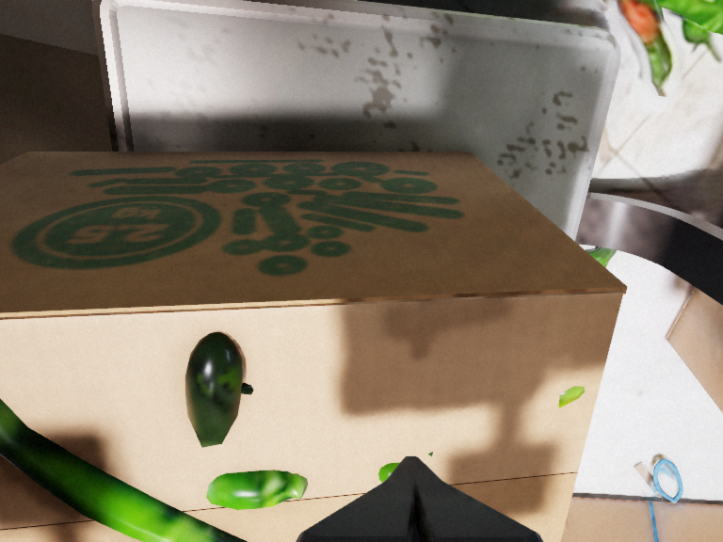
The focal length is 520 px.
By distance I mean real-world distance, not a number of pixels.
A straight line from pixel (396, 46) to pixel (539, 346) would be 0.231 metres long.
Between pixel (203, 205) and pixel (515, 219), the distance is 0.149 metres.
The camera sees pixel (224, 202) at a depth of 0.258 metres.
